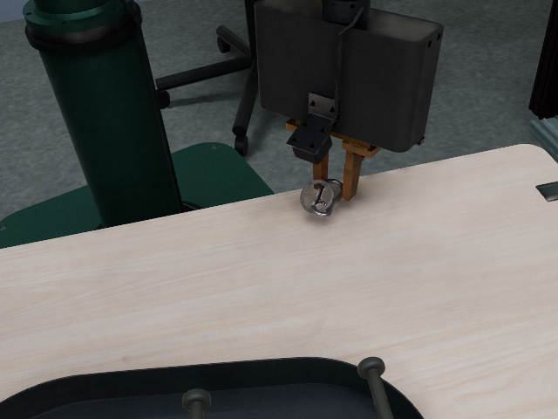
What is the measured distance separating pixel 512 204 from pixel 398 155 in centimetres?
109.5

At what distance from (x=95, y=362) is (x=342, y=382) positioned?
17.9 centimetres

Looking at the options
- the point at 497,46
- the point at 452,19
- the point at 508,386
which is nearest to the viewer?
the point at 508,386

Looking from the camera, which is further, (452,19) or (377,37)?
(452,19)

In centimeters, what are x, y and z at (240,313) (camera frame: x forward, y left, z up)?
(47.4, 3.0, -8.0)

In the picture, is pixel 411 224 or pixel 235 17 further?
pixel 235 17

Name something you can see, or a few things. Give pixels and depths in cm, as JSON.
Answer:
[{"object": "silver carabiner clip", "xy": [322, 188], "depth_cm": 54.6}]

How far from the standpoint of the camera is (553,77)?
4.951 feet

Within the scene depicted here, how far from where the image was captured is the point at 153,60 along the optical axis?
2105 millimetres

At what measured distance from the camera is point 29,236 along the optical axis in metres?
1.13

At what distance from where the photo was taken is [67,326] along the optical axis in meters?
0.48

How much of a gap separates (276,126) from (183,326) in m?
1.34

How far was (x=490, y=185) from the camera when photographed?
562 mm

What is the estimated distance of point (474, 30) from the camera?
210.0 centimetres

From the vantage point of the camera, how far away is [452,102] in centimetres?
178.7

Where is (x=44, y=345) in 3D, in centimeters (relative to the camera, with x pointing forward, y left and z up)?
(46.6, 17.6, -10.2)

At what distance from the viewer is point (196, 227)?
1.803ft

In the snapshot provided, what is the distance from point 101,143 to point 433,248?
0.51 metres
